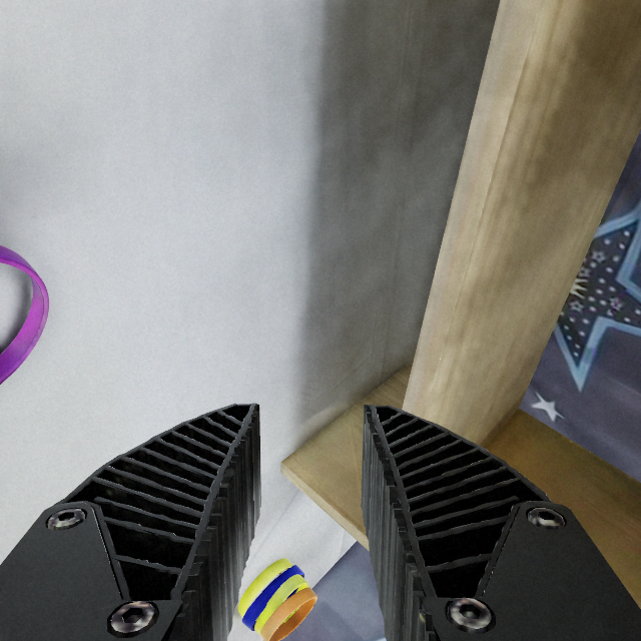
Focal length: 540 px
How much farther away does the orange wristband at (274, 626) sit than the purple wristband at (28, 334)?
Around 0.280 metres deeper.

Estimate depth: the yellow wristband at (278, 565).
0.524 metres from the camera.

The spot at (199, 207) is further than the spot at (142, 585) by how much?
Roughly 0.177 metres.

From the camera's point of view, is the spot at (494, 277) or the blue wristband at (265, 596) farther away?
The blue wristband at (265, 596), by depth.

